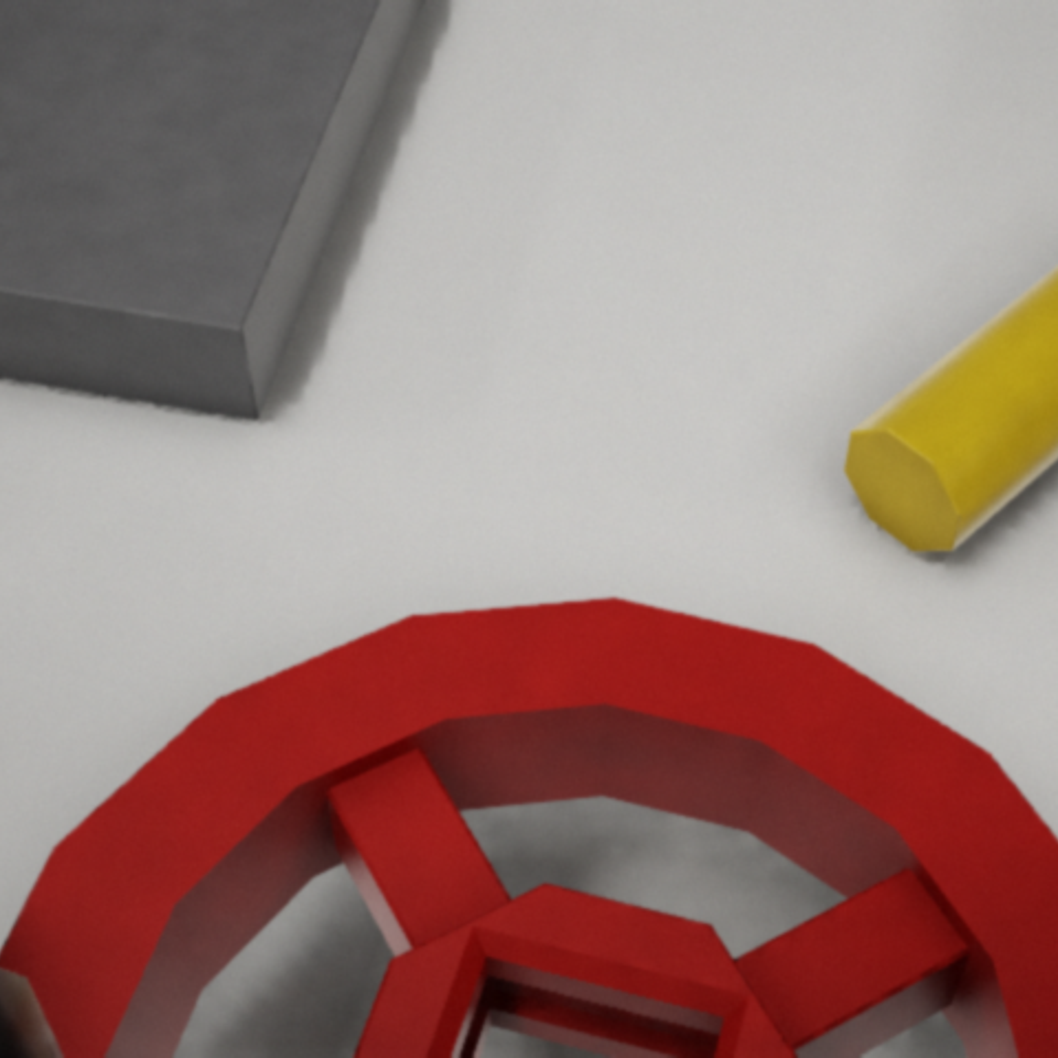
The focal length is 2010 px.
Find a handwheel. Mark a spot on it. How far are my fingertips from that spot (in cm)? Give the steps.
Where the fingertips would meet: pixel (572, 1000), depth ≈ 12.4 cm
Handwheel: pixel (768, 759), depth ≈ 13.5 cm
Ahead = object depth - fingertip depth = 13.5 - 12.4 = 1.1 cm
Right of the fingertips ≈ 1.3 cm
Down from the fingertips ≈ -1.4 cm
Distance = √(ahead² + right² + down²) = √(1.1² + 1.3² + (-1.4)²) = 2.2 cm
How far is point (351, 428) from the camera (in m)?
0.190
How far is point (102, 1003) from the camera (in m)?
0.120
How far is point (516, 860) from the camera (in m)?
0.164
